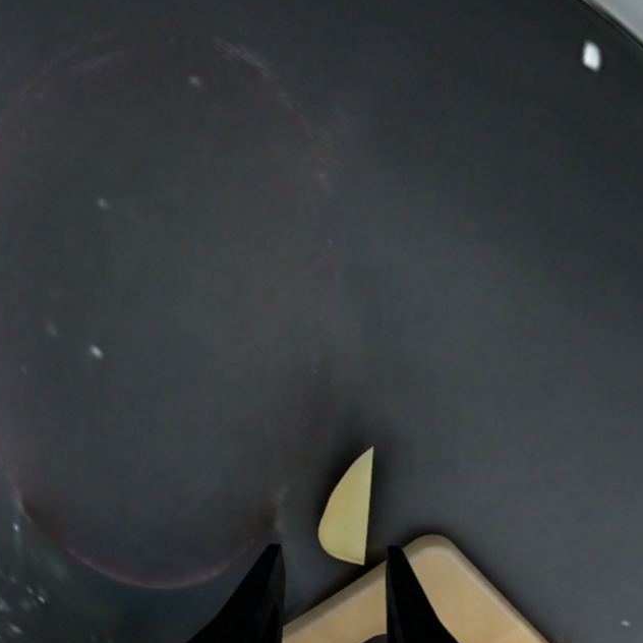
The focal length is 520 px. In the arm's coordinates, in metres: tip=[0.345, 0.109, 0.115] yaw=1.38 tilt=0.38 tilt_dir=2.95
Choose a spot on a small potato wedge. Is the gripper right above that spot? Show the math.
Small potato wedge: pixel (353, 514)
Where the gripper would land: (341, 488)
Error right in the picture ~ 0.004 m
Error up in the picture ~ -0.009 m
Picture right, in the arm's axes = (cos(yaw), sin(yaw)) = (cos(1.38), sin(1.38)) = (0.190, 0.982)
Picture up, in the arm's axes = (-sin(yaw), cos(yaw)) = (-0.982, 0.190)
Move = error right * picture right + error up * picture up = 0.004 * (0.190, 0.982) + (-0.009) * (-0.982, 0.190) = (0.010, 0.002) m
Goal = tip + move = (0.345, 0.109) + (0.010, 0.002) = (0.355, 0.111) m
Distance to move = sqrt(0.010**2 + 0.002**2) = 0.010 m
Lined up (within 0.02 m)? 0.010 < 0.02, so yes
